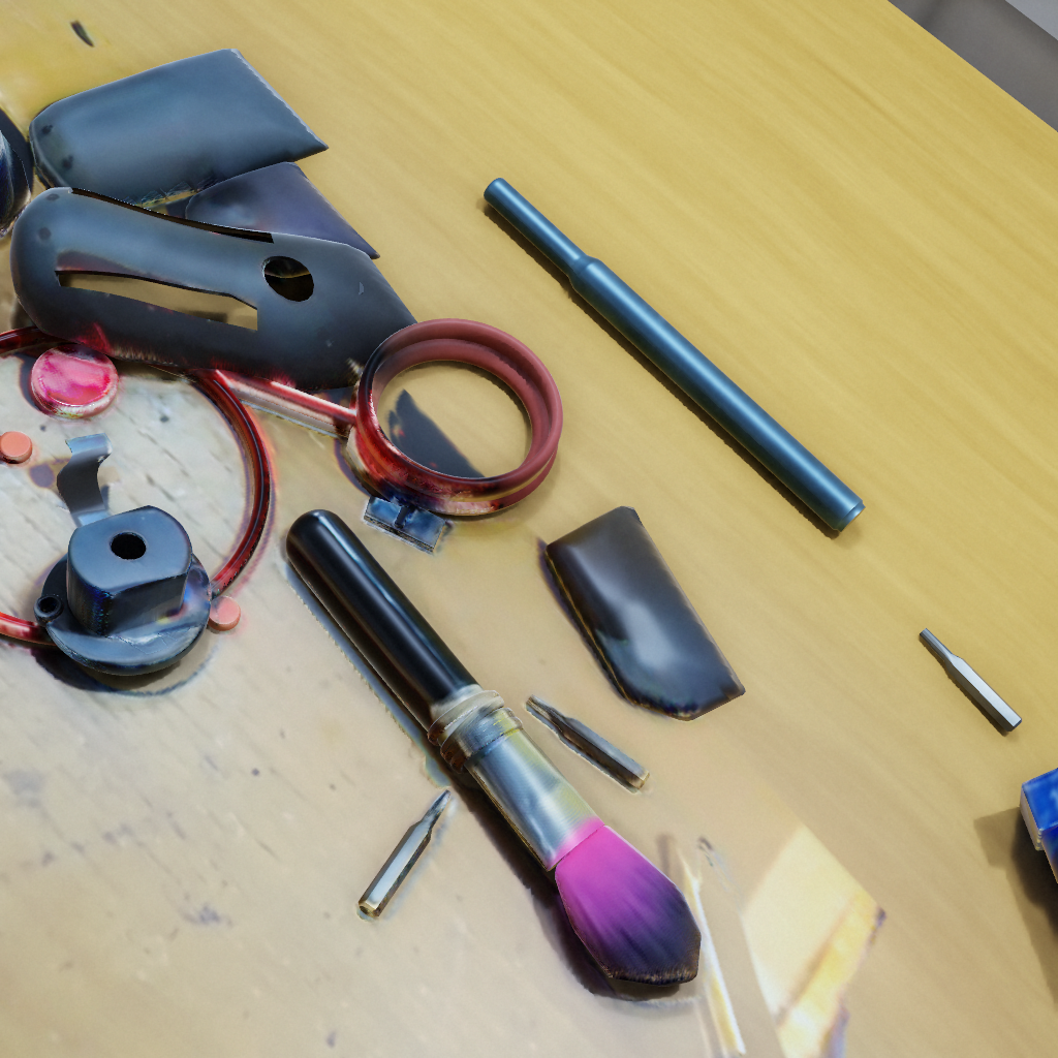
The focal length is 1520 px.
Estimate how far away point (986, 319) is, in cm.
38.9
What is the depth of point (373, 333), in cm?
32.8
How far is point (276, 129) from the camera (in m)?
0.353
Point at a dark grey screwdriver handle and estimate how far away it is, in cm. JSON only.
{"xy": [800, 467], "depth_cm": 33.9}
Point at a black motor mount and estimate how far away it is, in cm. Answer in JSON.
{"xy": [111, 598], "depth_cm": 26.7}
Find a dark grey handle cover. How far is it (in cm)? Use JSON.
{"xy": [318, 341], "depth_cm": 32.0}
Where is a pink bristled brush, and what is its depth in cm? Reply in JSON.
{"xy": [338, 568], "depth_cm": 29.4}
